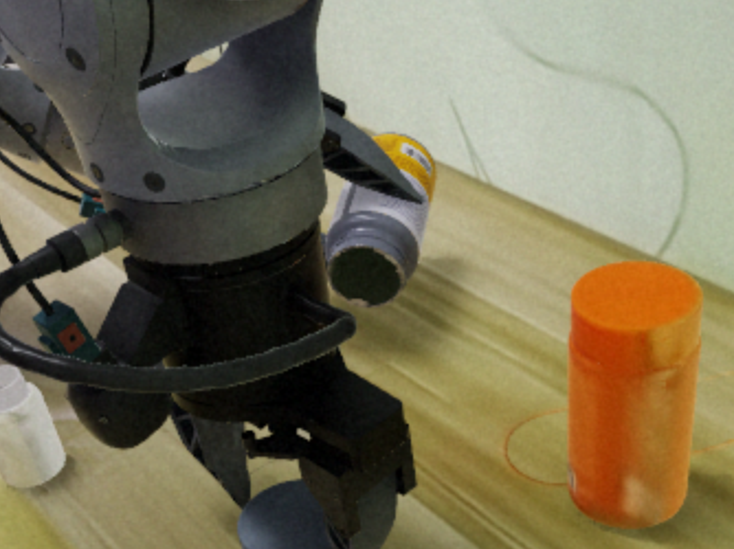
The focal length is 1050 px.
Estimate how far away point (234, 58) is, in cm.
36.8
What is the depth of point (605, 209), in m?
0.647
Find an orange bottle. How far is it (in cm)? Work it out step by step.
Location: (627, 486)
Edges: (567, 427), (691, 434)
Size in pixels = sqrt((691 - 567)^2 + (434 - 427)^2) = 124 px
Real size ≈ 5.1 cm
Depth = focal length * real size / size in pixels = 1050 * 5.1 / 124 = 43.2 cm
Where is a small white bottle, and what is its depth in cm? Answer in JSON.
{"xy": [7, 409], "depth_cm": 49.6}
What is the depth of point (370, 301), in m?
0.566
